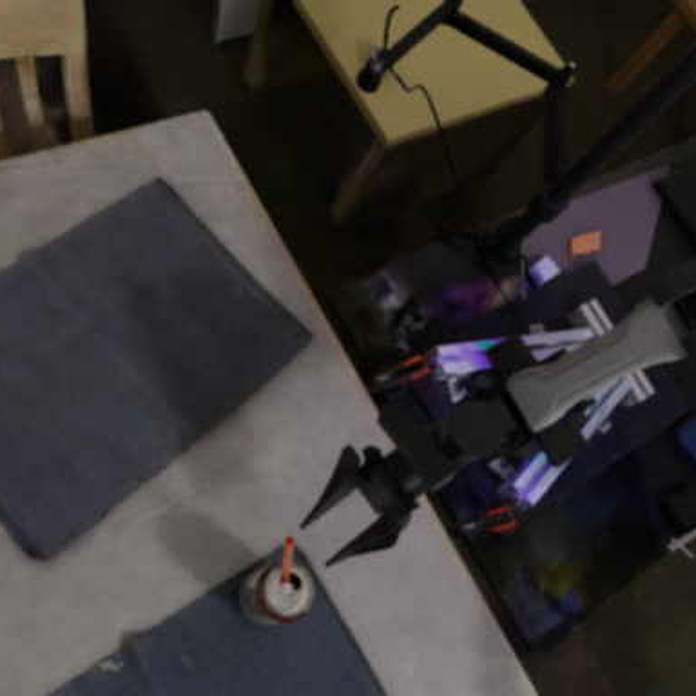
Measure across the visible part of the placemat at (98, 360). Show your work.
True size ≈ 32.8 cm
Opposite edges: (18, 260), (176, 458)
Apparent size = √((176 - 18)² + (458 - 260)²) = 253 px
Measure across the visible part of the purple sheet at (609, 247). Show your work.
True size ≈ 17.8 cm
Opposite edges: (589, 194), (622, 280)
Apparent size = √((622 - 589)² + (280 - 194)²) = 92 px
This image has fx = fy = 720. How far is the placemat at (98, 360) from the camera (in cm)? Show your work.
Depth = focal length × true size / apparent size = 720 × 32.8 / 253 = 93.3 cm
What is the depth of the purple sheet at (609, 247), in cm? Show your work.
Depth = focal length × true size / apparent size = 720 × 17.8 / 92 = 139.3 cm
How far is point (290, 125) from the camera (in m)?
2.094
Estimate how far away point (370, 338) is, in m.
1.084
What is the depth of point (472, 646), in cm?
94.4
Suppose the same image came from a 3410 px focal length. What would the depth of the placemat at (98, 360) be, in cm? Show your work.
Depth = focal length × true size / apparent size = 3410 × 32.8 / 253 = 442.1 cm
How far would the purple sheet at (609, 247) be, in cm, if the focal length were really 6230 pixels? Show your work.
Depth = focal length × true size / apparent size = 6230 × 17.8 / 92 = 1205.4 cm
